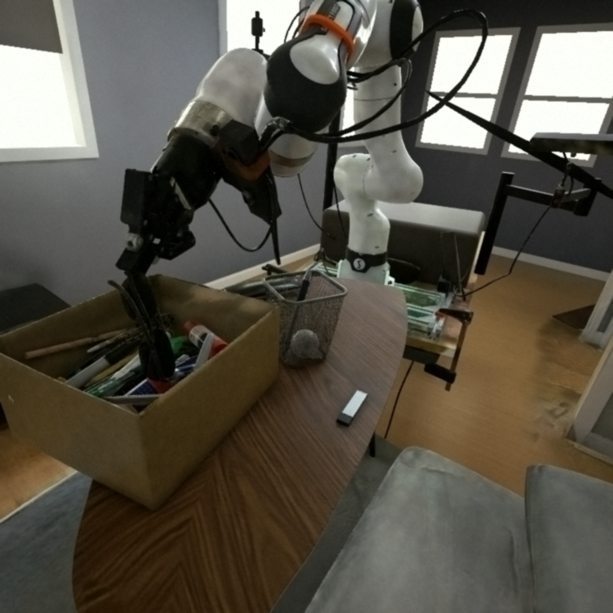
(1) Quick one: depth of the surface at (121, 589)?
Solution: 286 mm
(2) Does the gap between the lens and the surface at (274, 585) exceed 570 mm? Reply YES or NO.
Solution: NO
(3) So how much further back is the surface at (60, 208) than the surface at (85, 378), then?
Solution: 1485 mm
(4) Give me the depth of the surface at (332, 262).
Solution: 1260 mm
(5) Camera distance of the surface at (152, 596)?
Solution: 283 mm
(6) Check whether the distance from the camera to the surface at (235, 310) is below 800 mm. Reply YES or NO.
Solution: YES
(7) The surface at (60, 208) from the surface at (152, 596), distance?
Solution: 2097 mm
